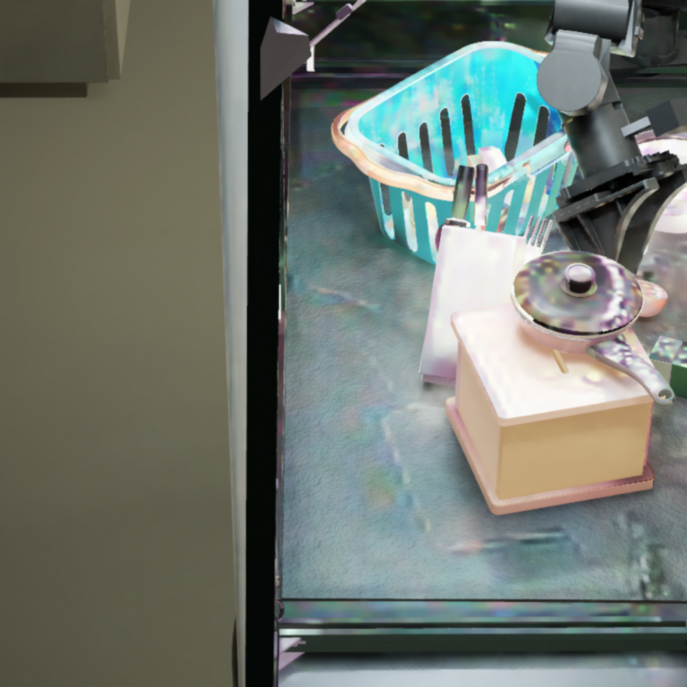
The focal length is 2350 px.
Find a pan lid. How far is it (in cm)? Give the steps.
Position in the image: (615, 295)
Edge pixels: (511, 294), (643, 294)
Size in the image = 643 − 511 = 132 px
Physical size ≈ 11.3 cm
Depth = focal length × physical size ÷ size in the image = 2350 × 11.3 ÷ 132 = 201.2 cm
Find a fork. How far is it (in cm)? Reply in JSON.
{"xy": [535, 252], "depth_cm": 219.1}
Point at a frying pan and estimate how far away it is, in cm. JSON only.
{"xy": [619, 358], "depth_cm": 196.4}
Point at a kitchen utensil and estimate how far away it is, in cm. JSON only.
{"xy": [465, 171], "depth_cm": 211.4}
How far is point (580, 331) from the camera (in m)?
1.97
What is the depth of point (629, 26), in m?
2.11
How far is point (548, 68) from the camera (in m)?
2.05
